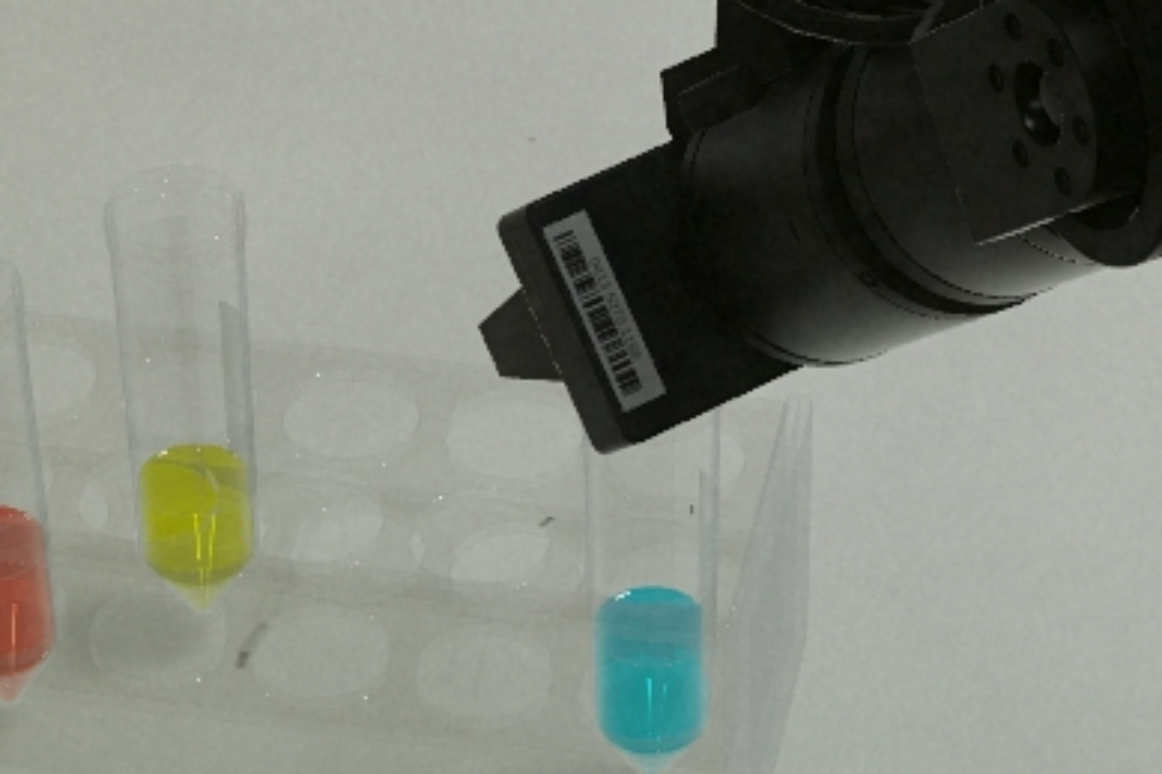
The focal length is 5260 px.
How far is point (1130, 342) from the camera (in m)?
1.312
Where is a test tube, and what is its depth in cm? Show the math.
Location: (156, 261)
Endpoints: (173, 164), (179, 429)
Size in pixels = √((179 − 173)² + (429 − 164)²) = 265 px
Actual size ≈ 5.9 cm
Distance = focal length × actual size ÷ size in pixels = 5260 × 5.9 ÷ 265 = 117.1 cm
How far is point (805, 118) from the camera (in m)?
0.946
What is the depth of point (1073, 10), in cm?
83.4
